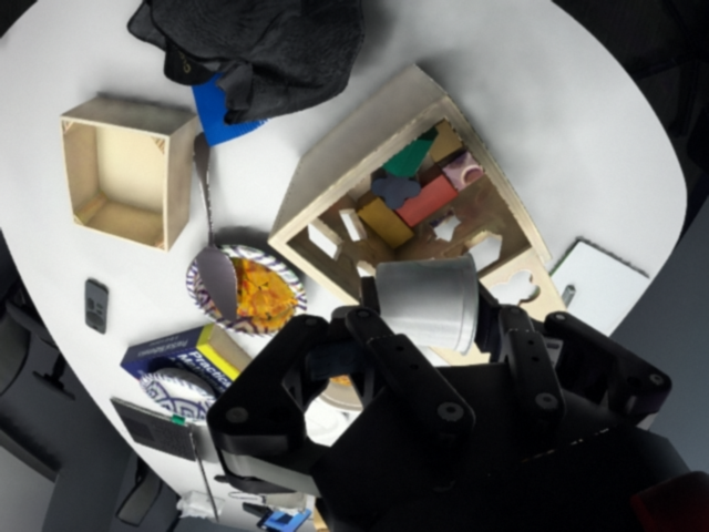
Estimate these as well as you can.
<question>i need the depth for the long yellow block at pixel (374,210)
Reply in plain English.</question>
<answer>Its depth is about 12.7 inches.</answer>
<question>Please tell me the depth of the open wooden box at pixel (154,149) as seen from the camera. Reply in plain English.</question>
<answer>The open wooden box at pixel (154,149) sits about 12.1 inches away.</answer>
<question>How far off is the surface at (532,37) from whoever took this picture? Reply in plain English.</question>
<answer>Maybe 9.3 inches.</answer>
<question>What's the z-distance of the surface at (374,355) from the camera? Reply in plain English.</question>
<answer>Approximately 3.8 inches.</answer>
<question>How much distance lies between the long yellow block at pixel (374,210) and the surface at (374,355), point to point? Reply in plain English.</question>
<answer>Roughly 9.4 inches in a straight line.</answer>
